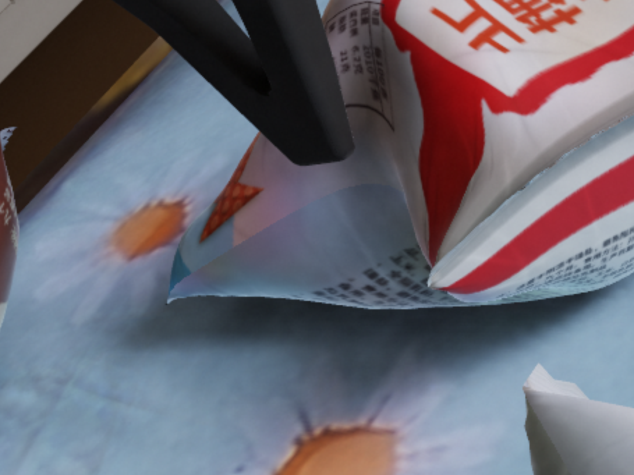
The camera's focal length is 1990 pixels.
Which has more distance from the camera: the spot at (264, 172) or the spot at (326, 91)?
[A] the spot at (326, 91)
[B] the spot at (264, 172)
[B] the spot at (264, 172)

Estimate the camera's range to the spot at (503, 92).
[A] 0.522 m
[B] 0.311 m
[B] 0.311 m

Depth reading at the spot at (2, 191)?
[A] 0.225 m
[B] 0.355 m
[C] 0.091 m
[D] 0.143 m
[B] 0.355 m

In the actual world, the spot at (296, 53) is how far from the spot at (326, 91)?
0.009 m

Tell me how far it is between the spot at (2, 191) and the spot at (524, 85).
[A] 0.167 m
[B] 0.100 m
[B] 0.100 m

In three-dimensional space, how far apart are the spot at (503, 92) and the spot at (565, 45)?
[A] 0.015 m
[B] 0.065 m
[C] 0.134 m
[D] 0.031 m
[A] 0.015 m

